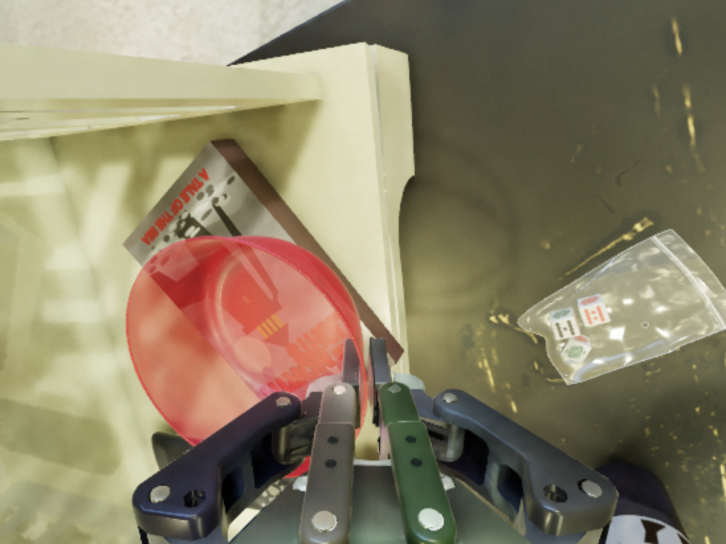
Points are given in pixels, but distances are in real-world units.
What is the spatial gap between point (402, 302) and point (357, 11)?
0.202 m

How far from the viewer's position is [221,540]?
113 mm

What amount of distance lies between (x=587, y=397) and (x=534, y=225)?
0.143 metres

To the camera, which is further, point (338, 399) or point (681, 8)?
point (681, 8)

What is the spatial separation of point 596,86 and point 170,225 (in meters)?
0.280

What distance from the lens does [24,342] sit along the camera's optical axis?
318 millimetres

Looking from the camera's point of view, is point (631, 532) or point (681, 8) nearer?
point (681, 8)

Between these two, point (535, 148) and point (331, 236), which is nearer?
point (331, 236)

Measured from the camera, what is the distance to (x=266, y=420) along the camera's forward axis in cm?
14.3

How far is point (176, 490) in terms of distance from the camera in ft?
0.381

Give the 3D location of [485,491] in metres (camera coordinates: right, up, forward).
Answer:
(0.039, -0.071, 0.145)

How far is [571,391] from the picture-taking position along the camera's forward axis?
1.172 ft

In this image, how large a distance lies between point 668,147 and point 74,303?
43.2 centimetres

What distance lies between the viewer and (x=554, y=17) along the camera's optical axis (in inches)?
11.15

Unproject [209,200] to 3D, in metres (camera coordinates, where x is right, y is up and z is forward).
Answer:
(-0.094, 0.043, 0.277)

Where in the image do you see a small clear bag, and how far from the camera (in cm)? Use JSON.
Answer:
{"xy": [595, 330], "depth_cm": 31.7}

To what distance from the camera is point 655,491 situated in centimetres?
33.3

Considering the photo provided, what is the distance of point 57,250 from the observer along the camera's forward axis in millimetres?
341
